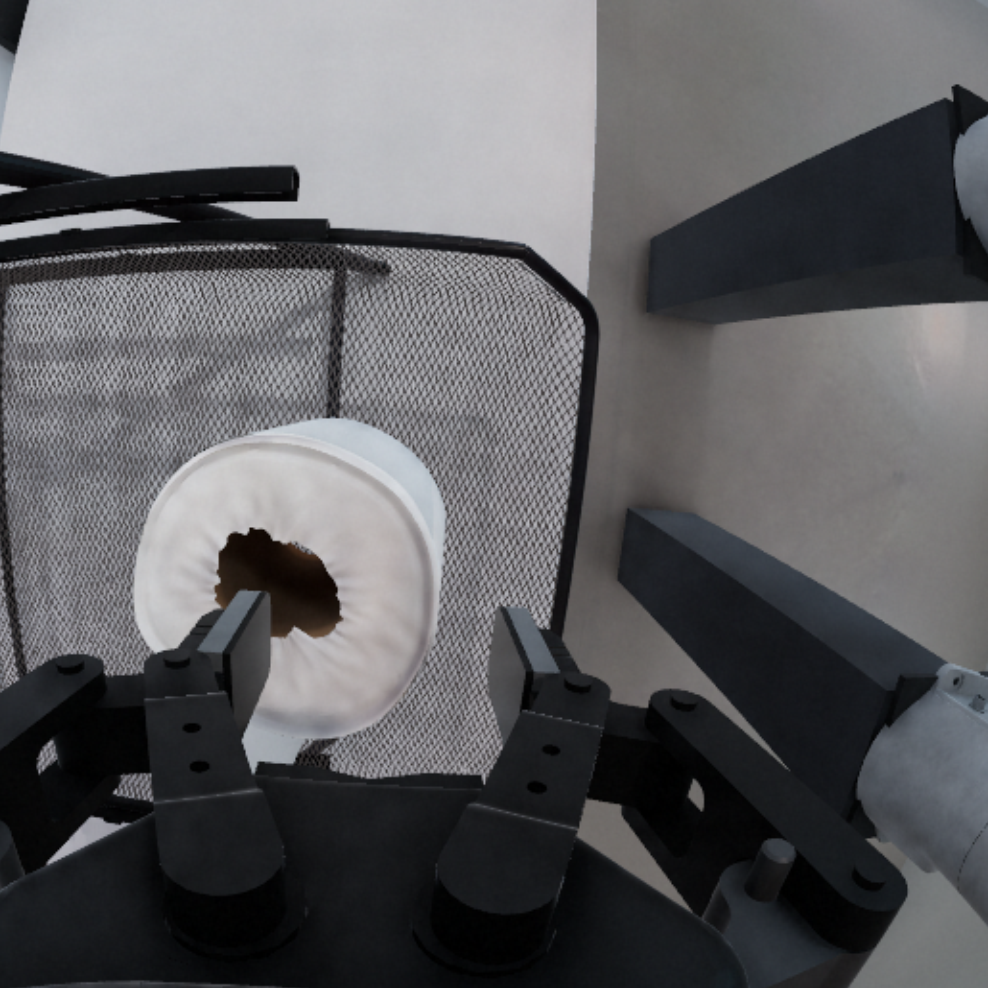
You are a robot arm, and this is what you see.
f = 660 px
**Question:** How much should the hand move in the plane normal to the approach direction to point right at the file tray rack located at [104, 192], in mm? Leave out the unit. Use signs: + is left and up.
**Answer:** (82, 120)

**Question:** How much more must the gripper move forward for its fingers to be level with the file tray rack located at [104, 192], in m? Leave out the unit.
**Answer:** 0.043

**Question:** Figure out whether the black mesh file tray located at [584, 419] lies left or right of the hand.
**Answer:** right

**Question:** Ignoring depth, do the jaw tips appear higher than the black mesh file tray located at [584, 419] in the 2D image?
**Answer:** no

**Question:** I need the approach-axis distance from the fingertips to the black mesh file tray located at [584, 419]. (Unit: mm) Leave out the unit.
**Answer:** 140

